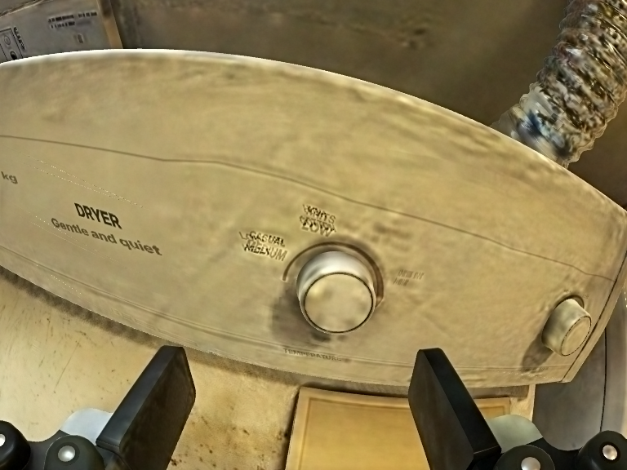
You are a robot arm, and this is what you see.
how far is the surface at column 360, row 333 away from the gripper tips
Measure in m. -> around 0.080 meters
how far is the dryer control knob seen at column 349, row 290 away from the gripper tips
Measure in m. -> around 0.051 meters
how far is the surface at column 377, row 0 away from the gripper tips
Measure in m. -> around 0.414 meters
how far is the surface at column 224, row 330 away from the gripper tips
Measure in m. -> around 0.087 meters
